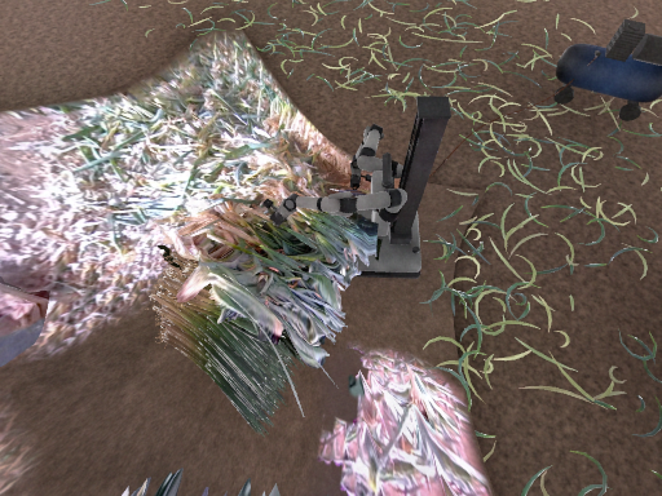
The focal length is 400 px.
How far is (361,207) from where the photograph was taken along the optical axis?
1.845m

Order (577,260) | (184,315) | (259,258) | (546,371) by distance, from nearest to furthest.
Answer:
1. (184,315)
2. (259,258)
3. (546,371)
4. (577,260)

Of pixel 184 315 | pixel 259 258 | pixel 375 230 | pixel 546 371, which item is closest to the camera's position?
pixel 184 315

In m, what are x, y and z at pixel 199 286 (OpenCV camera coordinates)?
(-0.575, 0.167, 1.752)

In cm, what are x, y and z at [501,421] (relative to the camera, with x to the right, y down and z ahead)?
(92.3, 94.4, 216.9)

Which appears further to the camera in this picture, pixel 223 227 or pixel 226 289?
pixel 223 227

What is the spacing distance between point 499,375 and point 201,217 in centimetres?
192.6

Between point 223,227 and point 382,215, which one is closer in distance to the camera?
point 382,215

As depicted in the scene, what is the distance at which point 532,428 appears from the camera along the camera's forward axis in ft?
7.066

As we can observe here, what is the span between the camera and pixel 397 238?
7.849ft

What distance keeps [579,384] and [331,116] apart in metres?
2.499

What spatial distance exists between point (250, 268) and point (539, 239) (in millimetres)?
1962

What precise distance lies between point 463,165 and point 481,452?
1917 millimetres

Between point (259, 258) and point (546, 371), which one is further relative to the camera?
point (546, 371)

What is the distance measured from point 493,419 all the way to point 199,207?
2023mm

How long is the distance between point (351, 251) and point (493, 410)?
1.178 meters

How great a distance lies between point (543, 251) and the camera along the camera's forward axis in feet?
8.691

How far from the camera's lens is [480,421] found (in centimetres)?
217.0

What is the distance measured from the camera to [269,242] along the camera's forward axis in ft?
7.241

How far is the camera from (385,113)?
324.2 centimetres

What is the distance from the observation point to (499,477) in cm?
204.8

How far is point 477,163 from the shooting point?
2.995 metres

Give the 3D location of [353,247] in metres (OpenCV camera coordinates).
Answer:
(0.119, -0.003, 2.105)
